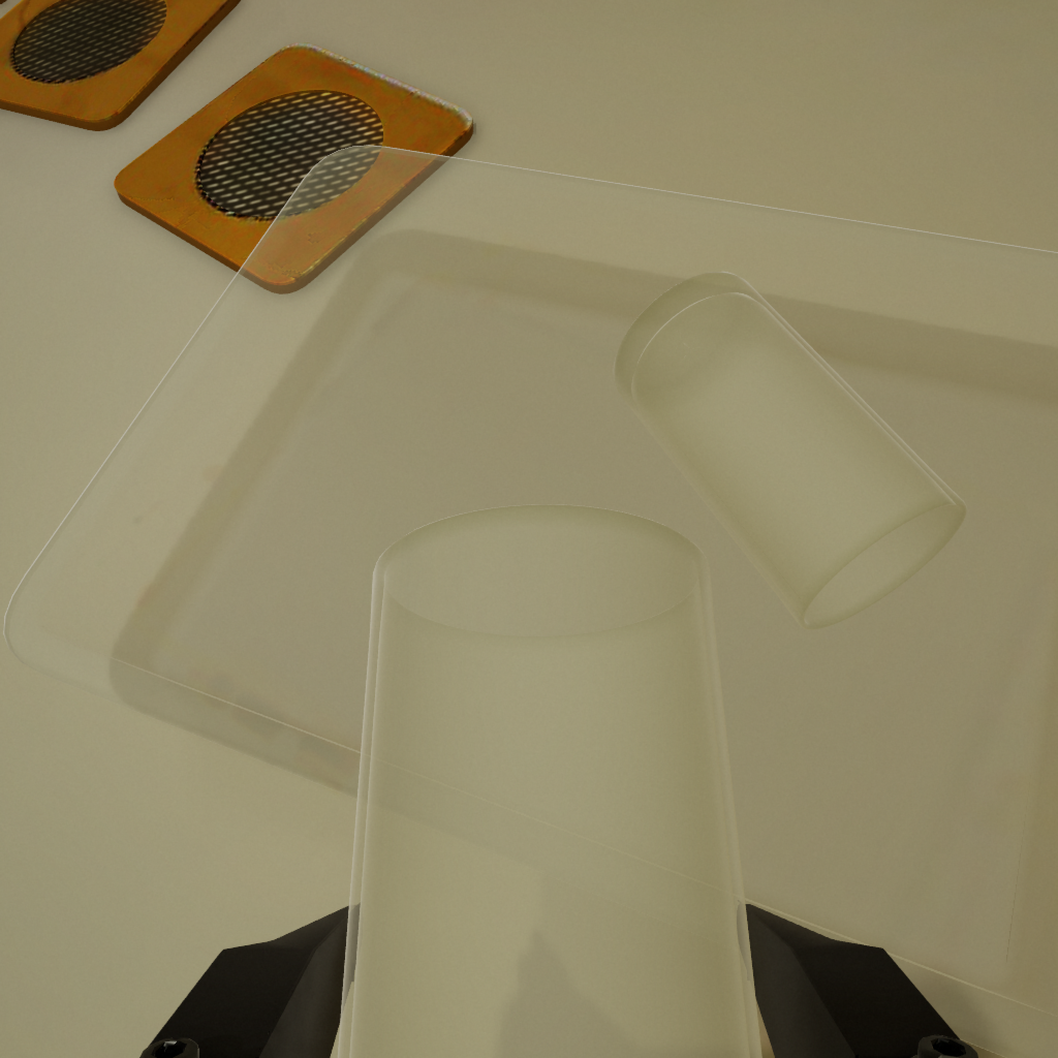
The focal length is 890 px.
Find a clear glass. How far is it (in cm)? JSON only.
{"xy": [596, 901], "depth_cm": 11.5}
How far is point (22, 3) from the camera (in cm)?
58.1
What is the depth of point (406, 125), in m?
0.468
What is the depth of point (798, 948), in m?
0.116
